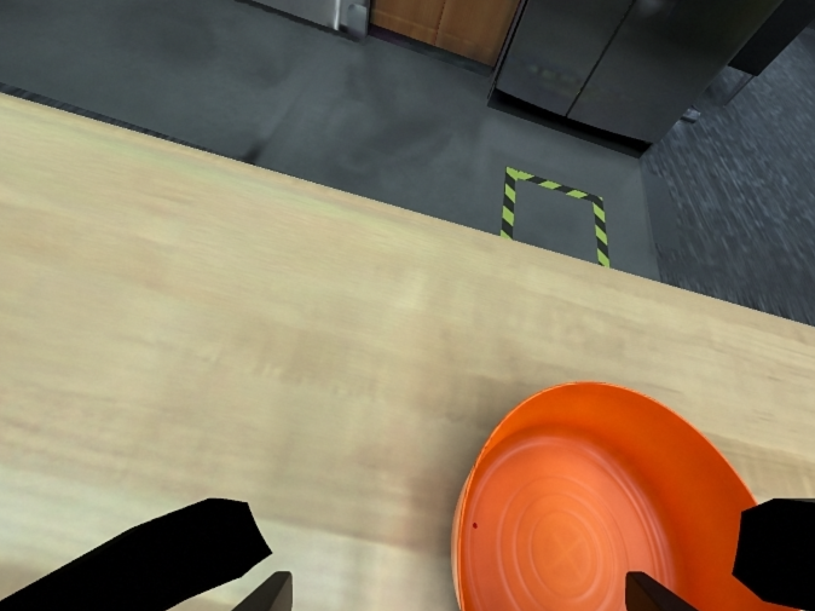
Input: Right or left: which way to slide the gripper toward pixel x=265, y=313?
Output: Left.
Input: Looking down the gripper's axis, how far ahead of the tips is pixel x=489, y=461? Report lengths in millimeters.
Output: 71 millimeters.
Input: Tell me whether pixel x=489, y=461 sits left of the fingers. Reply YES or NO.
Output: NO.
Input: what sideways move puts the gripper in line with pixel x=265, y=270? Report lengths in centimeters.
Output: Left 9.2 centimeters.
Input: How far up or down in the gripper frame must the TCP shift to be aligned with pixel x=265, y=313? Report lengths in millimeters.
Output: Up 61 millimeters.
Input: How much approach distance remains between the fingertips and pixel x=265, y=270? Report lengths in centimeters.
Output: 10.3 centimeters.
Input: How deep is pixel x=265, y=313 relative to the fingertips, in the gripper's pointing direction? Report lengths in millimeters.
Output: 91 millimeters.
